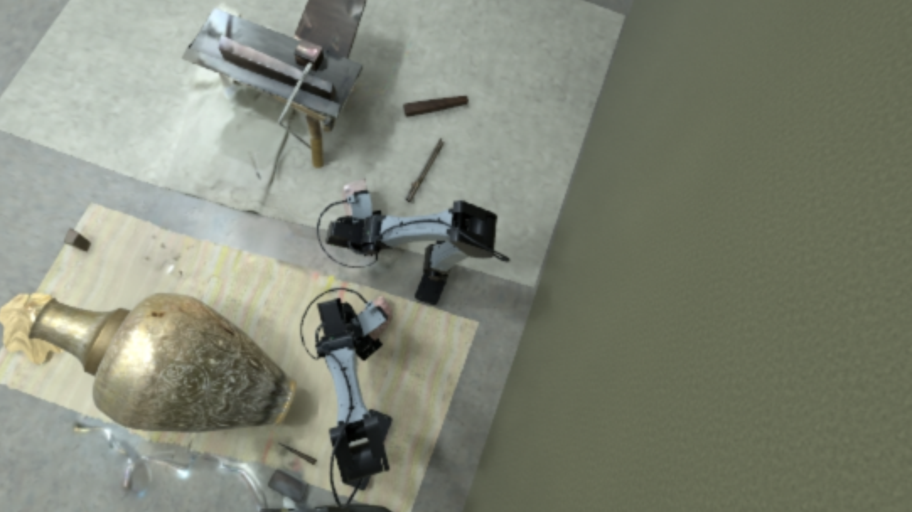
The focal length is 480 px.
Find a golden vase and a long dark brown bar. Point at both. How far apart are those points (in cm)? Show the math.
Golden vase: pixel (213, 371), depth: about 104.7 cm
Long dark brown bar: pixel (284, 71), depth: about 119.2 cm
Gap in the image plane: about 73.3 cm
Depth gap = 119.2 - 104.7 = 14.5 cm
Distance = sqrt(gap in the image plane^2 + depth gap^2) = sqrt(73.3^2 + 14.5^2) = 74.7 cm
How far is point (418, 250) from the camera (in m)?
1.426
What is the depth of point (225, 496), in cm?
123.1
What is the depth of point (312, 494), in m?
1.251
